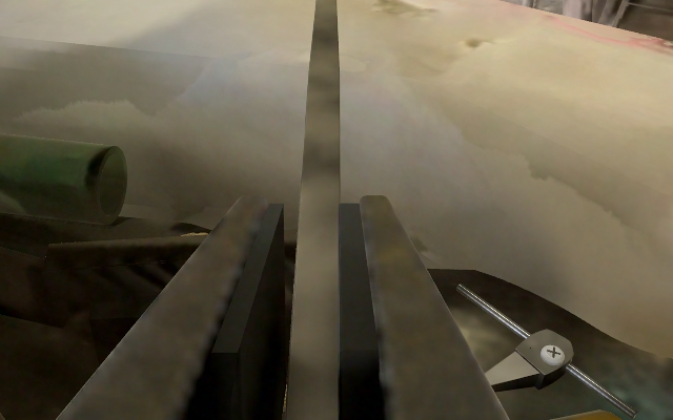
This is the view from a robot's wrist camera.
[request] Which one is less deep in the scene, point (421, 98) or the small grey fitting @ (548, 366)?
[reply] the small grey fitting @ (548, 366)
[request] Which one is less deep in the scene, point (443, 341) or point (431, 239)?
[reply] point (443, 341)
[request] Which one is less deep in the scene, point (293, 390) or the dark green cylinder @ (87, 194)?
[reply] point (293, 390)
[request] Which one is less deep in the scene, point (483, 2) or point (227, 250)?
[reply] point (227, 250)
